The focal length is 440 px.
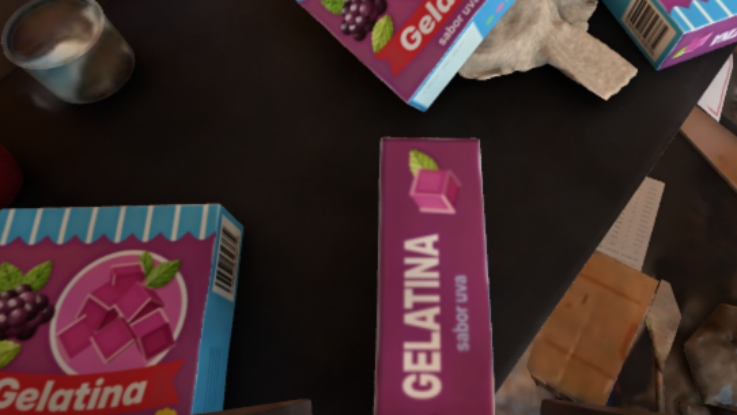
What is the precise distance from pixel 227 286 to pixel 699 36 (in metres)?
0.249

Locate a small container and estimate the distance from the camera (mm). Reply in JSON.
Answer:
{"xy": [49, 33], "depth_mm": 233}

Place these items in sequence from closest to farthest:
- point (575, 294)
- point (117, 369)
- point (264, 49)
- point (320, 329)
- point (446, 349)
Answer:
point (446, 349) → point (117, 369) → point (320, 329) → point (264, 49) → point (575, 294)

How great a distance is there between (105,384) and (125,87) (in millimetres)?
156

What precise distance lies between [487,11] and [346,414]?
17.8 cm

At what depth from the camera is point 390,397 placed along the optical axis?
0.297 feet

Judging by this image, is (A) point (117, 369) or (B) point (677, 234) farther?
(B) point (677, 234)

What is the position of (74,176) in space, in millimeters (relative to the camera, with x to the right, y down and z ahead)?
(-140, -14, 230)

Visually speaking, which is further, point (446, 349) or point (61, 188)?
point (61, 188)

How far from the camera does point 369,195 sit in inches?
8.25

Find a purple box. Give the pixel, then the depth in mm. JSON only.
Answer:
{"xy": [433, 399], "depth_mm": 89}

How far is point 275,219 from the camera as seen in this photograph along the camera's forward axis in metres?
0.209

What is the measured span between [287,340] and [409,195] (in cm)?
10.6

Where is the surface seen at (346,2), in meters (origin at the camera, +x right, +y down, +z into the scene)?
(-0.009, -0.094, 0.212)

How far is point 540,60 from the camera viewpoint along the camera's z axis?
8.85 inches

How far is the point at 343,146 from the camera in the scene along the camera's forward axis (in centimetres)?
22.2

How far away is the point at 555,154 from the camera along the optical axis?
0.208 metres

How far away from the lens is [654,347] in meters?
0.415

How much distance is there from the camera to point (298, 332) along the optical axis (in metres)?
0.186
